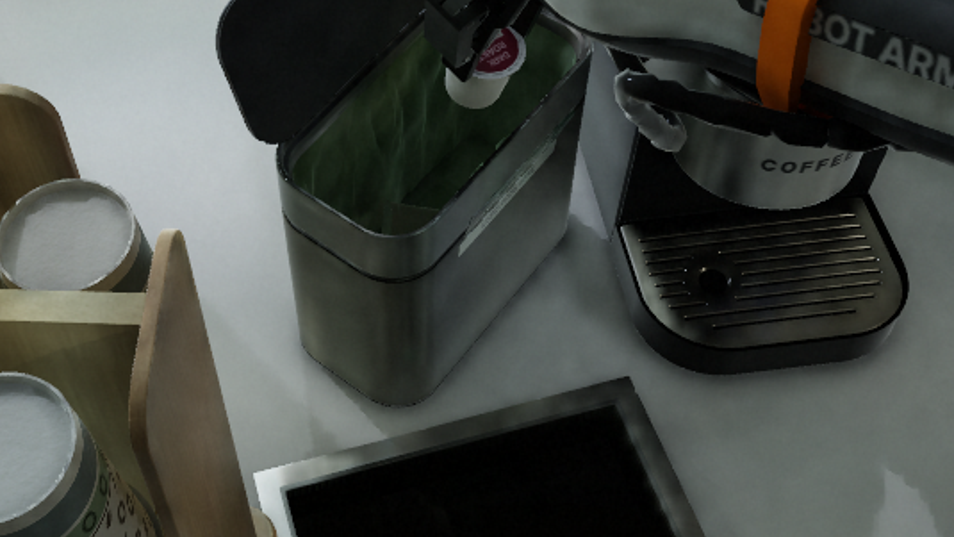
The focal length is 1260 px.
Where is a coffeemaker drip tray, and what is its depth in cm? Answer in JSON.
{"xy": [755, 297], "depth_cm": 93.9}
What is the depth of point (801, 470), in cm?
89.2
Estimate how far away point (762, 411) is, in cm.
92.2
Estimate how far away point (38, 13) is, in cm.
124.4
